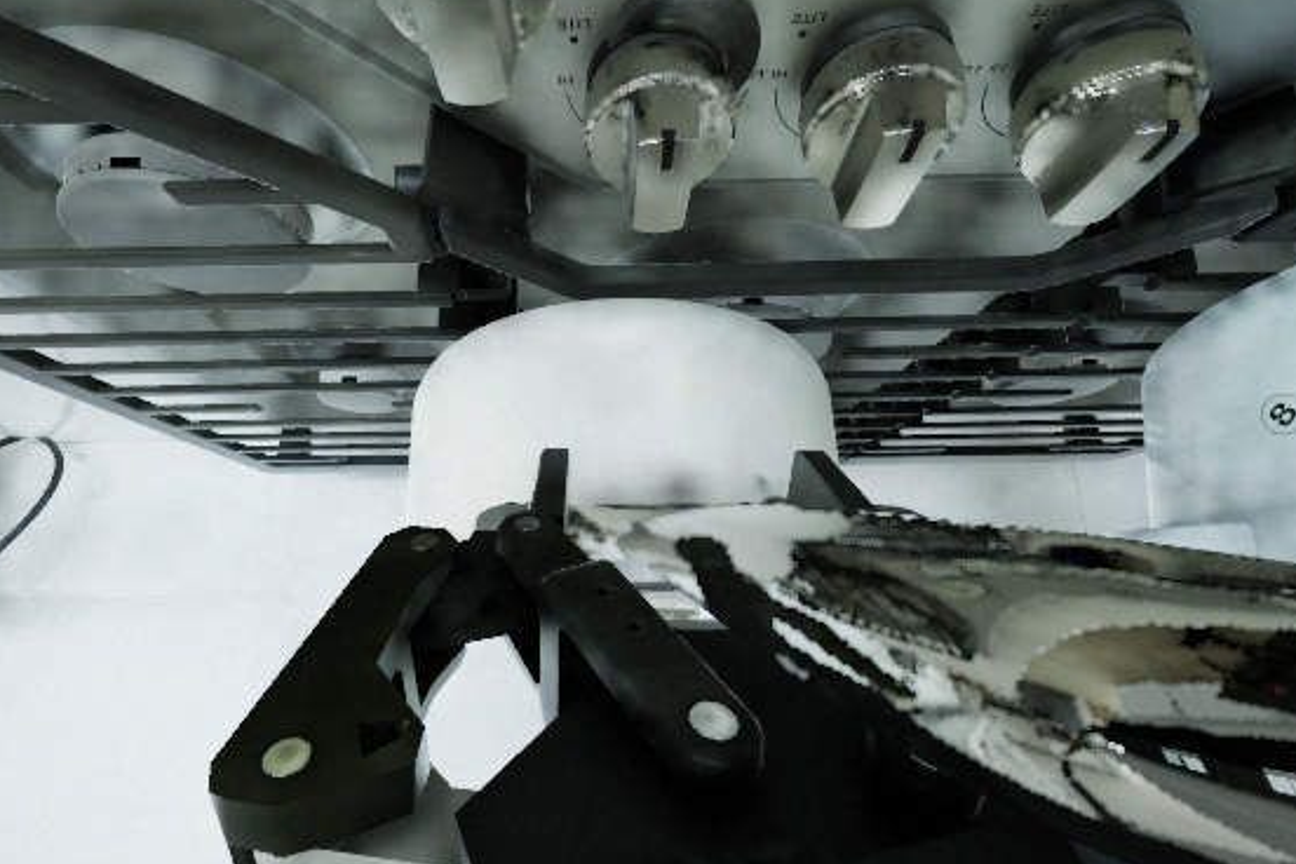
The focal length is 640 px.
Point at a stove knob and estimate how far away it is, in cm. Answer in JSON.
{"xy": [867, 116], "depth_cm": 16.8}
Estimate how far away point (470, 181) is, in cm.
20.3
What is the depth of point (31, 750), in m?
0.61
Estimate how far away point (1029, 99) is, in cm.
17.9
